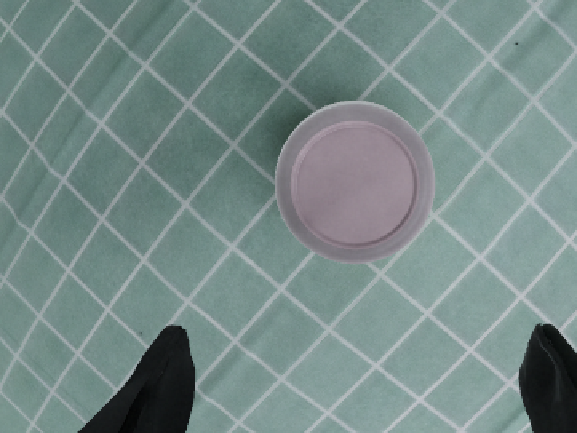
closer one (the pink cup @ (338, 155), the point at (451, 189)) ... The pink cup @ (338, 155)
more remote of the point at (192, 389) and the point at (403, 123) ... The point at (403, 123)
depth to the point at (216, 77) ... 28.4 cm
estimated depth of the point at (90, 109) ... 29.3 cm
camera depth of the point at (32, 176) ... 30.9 cm
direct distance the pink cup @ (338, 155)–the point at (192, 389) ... 9.0 cm
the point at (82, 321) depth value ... 31.8 cm
